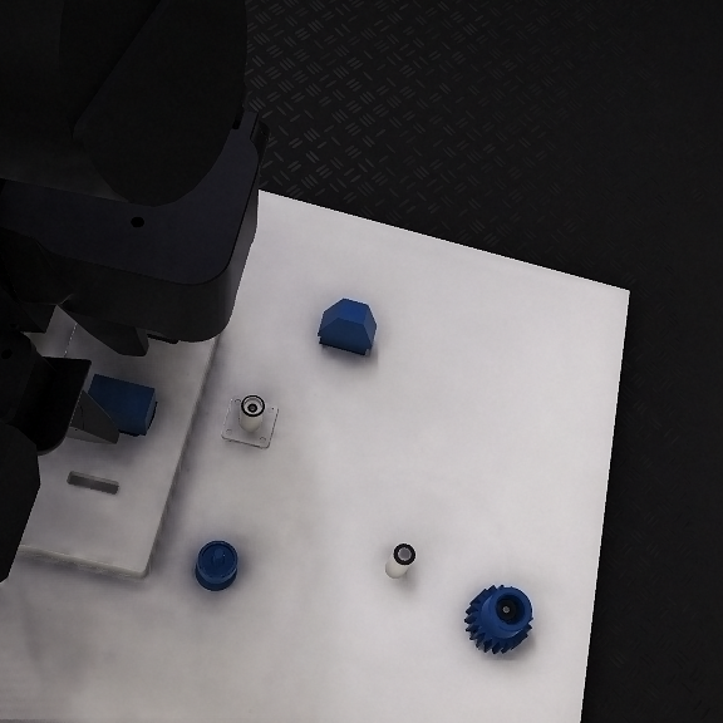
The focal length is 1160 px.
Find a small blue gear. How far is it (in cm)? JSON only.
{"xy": [500, 642], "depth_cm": 40.5}
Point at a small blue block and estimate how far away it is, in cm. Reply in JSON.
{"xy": [357, 321], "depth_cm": 42.9}
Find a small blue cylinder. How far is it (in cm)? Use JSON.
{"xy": [212, 569], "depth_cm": 39.1}
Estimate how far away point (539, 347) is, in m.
0.47
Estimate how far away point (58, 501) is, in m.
0.39
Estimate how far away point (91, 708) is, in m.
0.38
